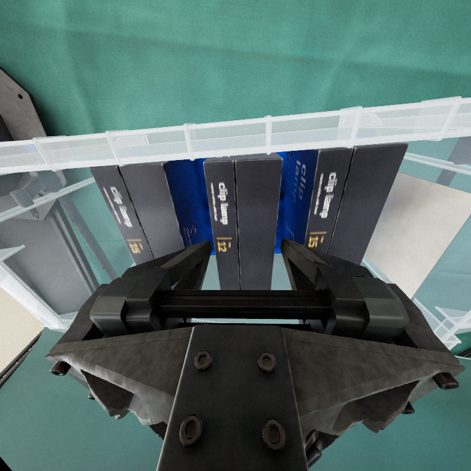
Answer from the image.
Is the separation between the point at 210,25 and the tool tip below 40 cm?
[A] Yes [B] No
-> A
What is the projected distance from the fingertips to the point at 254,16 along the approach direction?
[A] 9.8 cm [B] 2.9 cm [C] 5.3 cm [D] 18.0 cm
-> A
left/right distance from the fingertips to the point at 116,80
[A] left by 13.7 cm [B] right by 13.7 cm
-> A
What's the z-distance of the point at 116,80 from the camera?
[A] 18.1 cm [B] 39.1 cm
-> A
